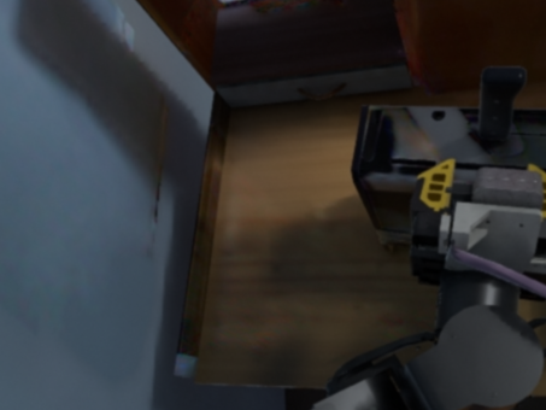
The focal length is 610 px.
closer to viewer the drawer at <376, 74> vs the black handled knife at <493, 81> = The black handled knife
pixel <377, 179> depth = 584 mm
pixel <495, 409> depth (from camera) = 323 mm
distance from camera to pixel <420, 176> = 478 mm
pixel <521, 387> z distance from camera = 318 mm
